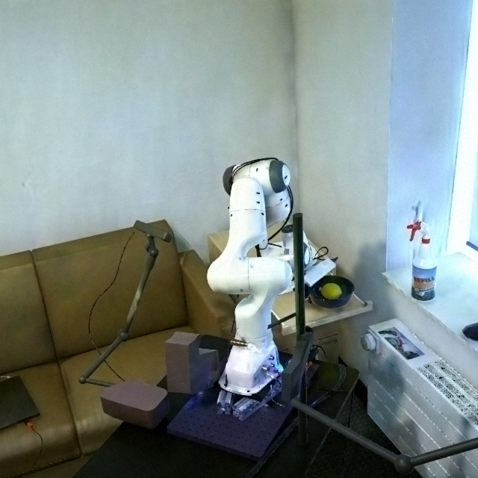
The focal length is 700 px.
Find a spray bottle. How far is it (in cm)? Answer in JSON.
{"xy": [426, 279], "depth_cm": 255.1}
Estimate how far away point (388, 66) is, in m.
2.466
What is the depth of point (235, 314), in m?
2.182
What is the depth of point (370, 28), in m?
2.518
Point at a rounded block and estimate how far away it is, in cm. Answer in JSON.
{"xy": [146, 411], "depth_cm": 209.2}
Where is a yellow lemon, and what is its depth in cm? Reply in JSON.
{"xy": [332, 290], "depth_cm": 276.1}
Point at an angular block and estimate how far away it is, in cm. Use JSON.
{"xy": [183, 364], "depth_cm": 211.3}
